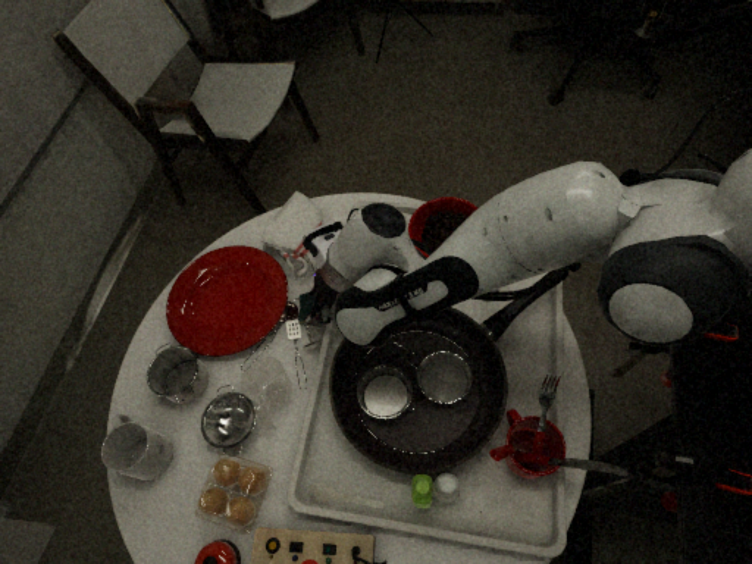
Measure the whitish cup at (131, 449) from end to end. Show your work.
Real size ≈ 12.2 cm
Edges: (105, 436), (168, 468)
Size in pixels = sqrt((168 - 105)^2 + (468 - 436)^2) = 71 px
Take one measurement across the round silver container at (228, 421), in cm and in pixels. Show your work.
Real size ≈ 9.2 cm
Edges: (205, 408), (249, 433)
Size in pixels = sqrt((249 - 205)^2 + (433 - 408)^2) = 51 px
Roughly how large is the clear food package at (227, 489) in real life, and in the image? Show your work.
Real size ≈ 9.9 cm
Edges: (205, 481), (262, 502)
Size in pixels = sqrt((262 - 205)^2 + (502 - 481)^2) = 61 px
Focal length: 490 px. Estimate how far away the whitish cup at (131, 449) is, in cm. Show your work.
Depth = focal length * real size / size in pixels = 490 * 12.2 / 71 = 84.2 cm
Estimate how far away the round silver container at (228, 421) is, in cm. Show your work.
Depth = focal length * real size / size in pixels = 490 * 9.2 / 51 = 88.4 cm
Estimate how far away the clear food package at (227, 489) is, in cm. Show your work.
Depth = focal length * real size / size in pixels = 490 * 9.9 / 61 = 79.5 cm
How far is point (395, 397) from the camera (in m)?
0.905
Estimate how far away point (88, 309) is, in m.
1.881
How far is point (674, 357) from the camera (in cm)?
70.0
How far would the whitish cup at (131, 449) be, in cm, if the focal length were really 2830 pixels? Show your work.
Depth = focal length * real size / size in pixels = 2830 * 12.2 / 71 = 486.3 cm
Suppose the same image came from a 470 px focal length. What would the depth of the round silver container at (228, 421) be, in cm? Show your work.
Depth = focal length * real size / size in pixels = 470 * 9.2 / 51 = 84.8 cm
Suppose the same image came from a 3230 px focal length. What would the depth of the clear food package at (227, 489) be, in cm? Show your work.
Depth = focal length * real size / size in pixels = 3230 * 9.9 / 61 = 524.2 cm
